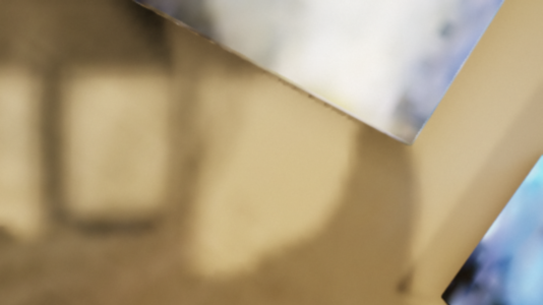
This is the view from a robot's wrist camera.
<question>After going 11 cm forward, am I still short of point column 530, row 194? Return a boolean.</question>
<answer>false</answer>
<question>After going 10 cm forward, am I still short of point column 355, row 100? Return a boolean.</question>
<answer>false</answer>
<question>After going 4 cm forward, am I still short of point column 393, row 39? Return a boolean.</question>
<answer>true</answer>
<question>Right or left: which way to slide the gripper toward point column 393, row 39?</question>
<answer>right</answer>
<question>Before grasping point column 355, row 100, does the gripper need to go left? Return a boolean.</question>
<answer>false</answer>
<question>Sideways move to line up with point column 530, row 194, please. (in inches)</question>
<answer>right by 3.5 in</answer>
